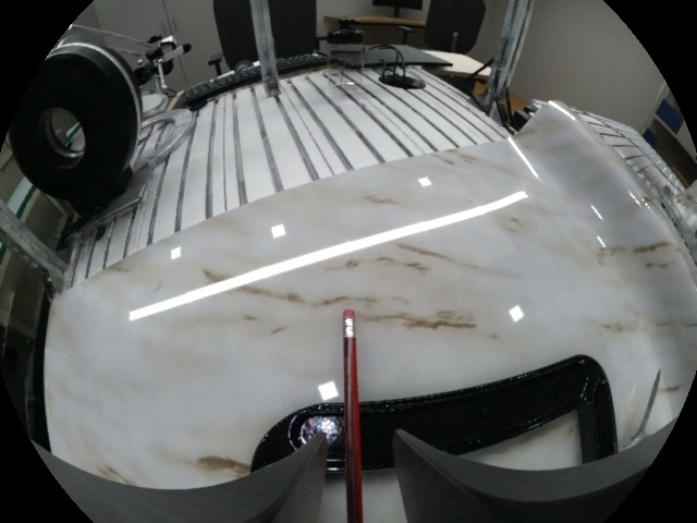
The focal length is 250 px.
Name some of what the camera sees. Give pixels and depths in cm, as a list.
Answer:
- red pencil (352, 484): 8.4 cm
- keyboard (207, 89): 39.4 cm

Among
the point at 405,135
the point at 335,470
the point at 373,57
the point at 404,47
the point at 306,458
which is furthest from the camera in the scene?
the point at 404,47

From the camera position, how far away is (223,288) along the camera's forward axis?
0.189 metres

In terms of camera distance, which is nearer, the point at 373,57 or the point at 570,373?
the point at 570,373

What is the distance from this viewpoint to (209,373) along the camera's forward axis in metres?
0.154

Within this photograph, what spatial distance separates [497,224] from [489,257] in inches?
1.81

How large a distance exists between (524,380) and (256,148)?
37.2 cm

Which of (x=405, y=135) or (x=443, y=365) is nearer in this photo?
(x=443, y=365)

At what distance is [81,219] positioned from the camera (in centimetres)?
22.3

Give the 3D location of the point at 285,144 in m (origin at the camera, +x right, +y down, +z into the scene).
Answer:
(-0.080, -0.150, 0.293)

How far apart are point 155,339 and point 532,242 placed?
371 mm

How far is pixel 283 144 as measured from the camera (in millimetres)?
293

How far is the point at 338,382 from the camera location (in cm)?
15.4

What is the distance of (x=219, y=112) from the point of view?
367 mm

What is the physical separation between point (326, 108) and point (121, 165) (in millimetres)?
322

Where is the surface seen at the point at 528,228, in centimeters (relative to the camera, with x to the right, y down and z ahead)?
(19.6, -3.6, 22.4)

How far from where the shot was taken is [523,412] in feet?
0.401

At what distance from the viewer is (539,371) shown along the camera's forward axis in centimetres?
13.4
